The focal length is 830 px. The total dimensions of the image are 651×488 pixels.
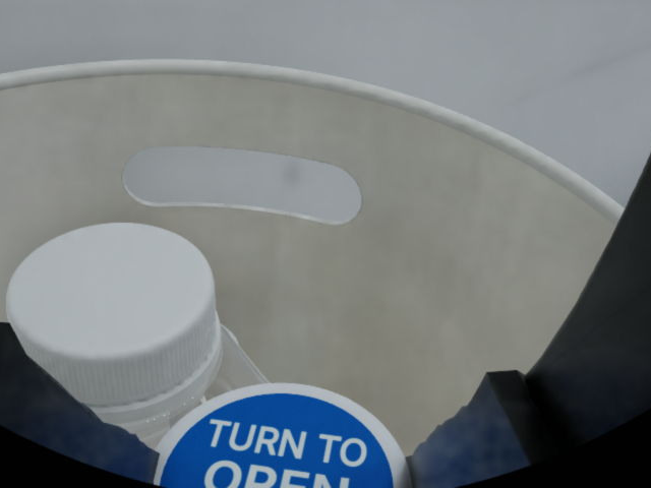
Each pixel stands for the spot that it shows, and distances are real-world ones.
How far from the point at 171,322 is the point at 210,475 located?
0.210 ft

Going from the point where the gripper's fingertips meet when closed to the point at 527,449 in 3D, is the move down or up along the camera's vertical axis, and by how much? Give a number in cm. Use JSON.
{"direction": "up", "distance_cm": 1.6}

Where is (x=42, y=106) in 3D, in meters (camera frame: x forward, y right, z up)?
(0.195, -0.067, 0.033)

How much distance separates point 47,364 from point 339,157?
0.301ft

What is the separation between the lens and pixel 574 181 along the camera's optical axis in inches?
6.68

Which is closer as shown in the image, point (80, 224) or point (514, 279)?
point (514, 279)

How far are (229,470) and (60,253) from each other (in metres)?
0.087

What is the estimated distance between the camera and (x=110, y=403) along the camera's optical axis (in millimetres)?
149

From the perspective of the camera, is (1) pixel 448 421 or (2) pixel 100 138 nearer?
(1) pixel 448 421

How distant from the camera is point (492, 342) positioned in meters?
0.203

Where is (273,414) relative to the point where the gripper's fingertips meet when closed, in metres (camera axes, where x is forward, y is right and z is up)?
(-0.015, 0.000, 0.009)

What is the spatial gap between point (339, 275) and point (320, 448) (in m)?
0.137

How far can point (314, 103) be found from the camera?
20.1 centimetres

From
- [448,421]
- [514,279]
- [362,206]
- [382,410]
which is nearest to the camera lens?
[448,421]

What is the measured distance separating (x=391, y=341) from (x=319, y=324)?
0.073 feet

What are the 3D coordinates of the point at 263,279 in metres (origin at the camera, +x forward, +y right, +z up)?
(0.235, -0.017, -0.010)

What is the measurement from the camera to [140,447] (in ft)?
0.267

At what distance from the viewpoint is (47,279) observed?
6.14 inches

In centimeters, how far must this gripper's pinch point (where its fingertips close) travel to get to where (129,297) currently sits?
5.7

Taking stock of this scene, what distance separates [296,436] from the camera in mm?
92

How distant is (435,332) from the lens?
21.8cm

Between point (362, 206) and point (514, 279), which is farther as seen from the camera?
point (362, 206)

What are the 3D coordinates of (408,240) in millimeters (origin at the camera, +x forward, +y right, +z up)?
(210, 21, 1)

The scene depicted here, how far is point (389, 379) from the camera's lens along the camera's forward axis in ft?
0.777

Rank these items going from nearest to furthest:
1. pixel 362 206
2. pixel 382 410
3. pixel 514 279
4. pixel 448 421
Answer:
pixel 448 421 < pixel 514 279 < pixel 362 206 < pixel 382 410

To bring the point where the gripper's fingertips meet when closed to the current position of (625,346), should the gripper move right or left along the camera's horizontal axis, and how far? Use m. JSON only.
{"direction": "right", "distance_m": 0.020}
